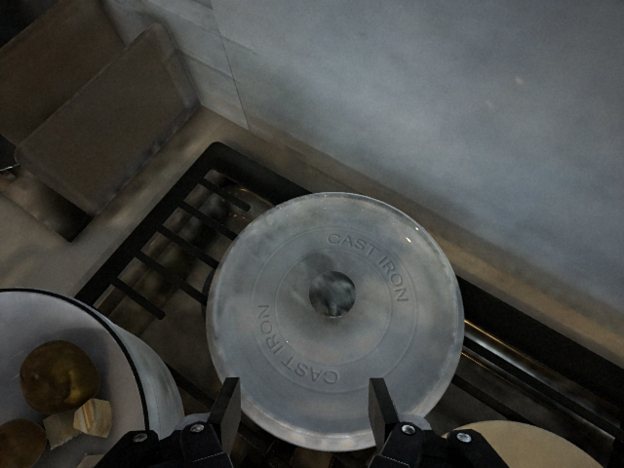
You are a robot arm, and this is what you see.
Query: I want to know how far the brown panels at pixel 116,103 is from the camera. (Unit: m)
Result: 0.405 meters
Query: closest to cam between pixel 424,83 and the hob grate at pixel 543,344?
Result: Pixel 424,83
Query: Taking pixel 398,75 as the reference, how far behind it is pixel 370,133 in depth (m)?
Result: 0.076 meters
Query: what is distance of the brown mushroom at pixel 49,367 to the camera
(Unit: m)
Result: 0.303 meters
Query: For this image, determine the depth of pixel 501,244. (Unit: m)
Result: 0.379 meters
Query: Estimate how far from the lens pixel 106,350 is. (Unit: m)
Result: 0.352 meters
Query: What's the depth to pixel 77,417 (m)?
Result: 0.309 meters
